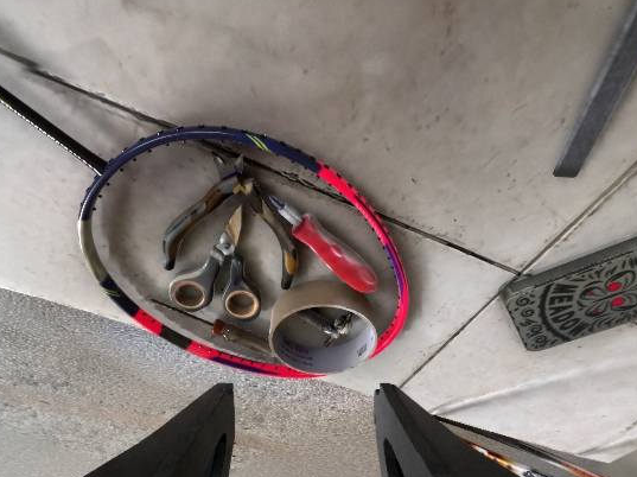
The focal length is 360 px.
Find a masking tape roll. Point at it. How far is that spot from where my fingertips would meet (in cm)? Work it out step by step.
Where the fingertips would meet: at (305, 401), depth ≈ 10.0 cm
Masking tape roll: at (307, 363), depth ≈ 29.9 cm
Ahead = object depth - fingertip depth = 29.9 - 10.0 = 19.9 cm
Right of the fingertips ≈ 0.0 cm
Down from the fingertips ≈ 8.2 cm
Total distance = √(ahead² + right² + down²) = √(19.9² + 0.0² + 8.2²) = 21.5 cm
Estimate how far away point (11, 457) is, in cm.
107.3
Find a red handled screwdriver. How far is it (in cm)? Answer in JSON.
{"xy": [333, 247], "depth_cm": 23.8}
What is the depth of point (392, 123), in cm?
20.9
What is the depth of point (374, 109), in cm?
20.5
